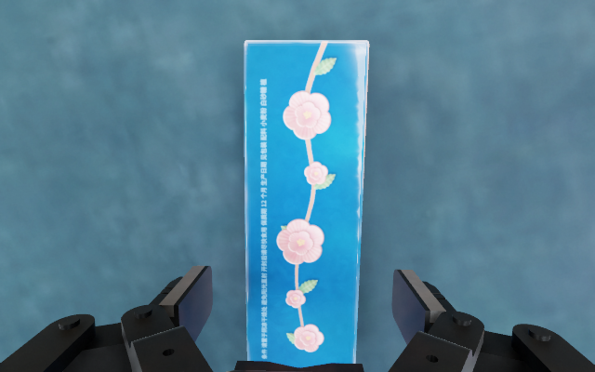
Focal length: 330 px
Question: Work out how far pixel (171, 73) is from the camera's viewpoint.
Answer: Its depth is about 0.184 metres.

Question: Which sits in front relative to the camera, pixel (590, 357) or pixel (270, 135)?
Answer: Closer: pixel (270, 135)

Question: How far back from the lens is the long blue box @ (307, 209)?
Answer: The camera is 0.139 metres from the long blue box @ (307, 209).

Question: Estimate the true distance between pixel (214, 330) and pixel (270, 135).
Answer: Estimated: 0.139 metres.

Question: camera-to-pixel (214, 330) minus camera-to-pixel (350, 234)?
Answer: My estimate is 0.066 metres.

Question: Depth estimate for pixel (529, 112), please.
Answer: Depth: 0.182 metres.

Question: Give me the depth of pixel (359, 62).
Answer: It's 0.130 metres away.

